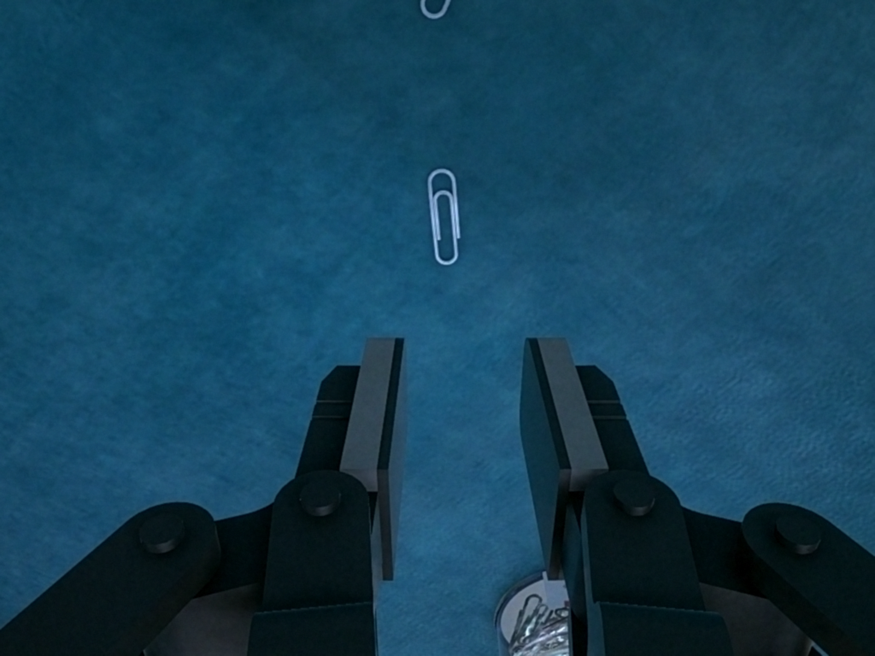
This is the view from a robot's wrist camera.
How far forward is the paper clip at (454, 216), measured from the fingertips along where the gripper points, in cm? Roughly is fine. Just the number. 8
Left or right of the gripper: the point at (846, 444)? right
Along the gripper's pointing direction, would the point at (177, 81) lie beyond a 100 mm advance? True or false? false
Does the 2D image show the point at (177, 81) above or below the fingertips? above
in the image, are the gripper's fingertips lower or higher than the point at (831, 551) higher
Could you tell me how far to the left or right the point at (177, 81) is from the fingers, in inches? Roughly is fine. 3 to the left
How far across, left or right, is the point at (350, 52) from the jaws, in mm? 26 to the left
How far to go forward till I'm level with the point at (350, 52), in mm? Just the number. 83
